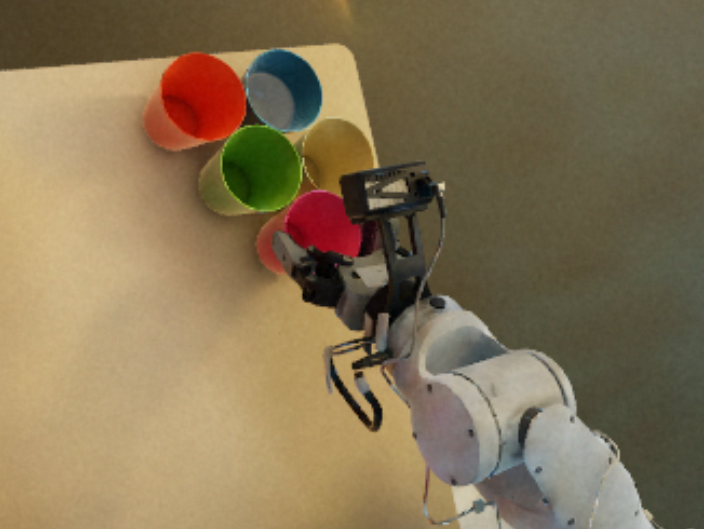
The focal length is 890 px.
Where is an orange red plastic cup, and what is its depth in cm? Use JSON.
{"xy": [188, 85], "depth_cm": 81.7}
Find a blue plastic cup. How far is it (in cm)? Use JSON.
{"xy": [271, 87], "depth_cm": 84.7}
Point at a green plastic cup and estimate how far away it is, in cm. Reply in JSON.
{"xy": [247, 184], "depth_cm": 86.1}
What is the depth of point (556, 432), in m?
0.60
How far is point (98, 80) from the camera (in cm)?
80.1
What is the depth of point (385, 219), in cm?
66.1
